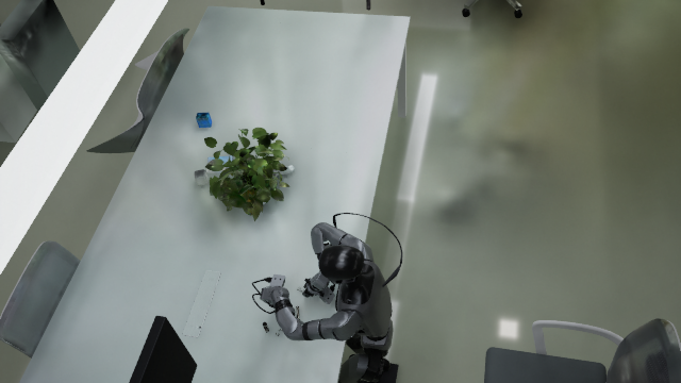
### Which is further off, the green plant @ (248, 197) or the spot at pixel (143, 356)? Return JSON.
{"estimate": "green plant @ (248, 197)"}

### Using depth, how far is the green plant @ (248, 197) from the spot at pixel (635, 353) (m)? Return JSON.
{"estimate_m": 1.59}

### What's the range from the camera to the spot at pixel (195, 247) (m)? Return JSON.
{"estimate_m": 2.69}

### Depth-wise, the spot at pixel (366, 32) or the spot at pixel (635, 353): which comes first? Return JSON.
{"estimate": "spot at pixel (635, 353)"}

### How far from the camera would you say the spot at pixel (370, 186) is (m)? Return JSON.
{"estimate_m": 2.81}

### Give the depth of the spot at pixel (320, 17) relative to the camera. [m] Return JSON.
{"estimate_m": 3.57}

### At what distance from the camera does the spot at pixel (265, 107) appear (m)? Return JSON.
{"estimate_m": 3.17}

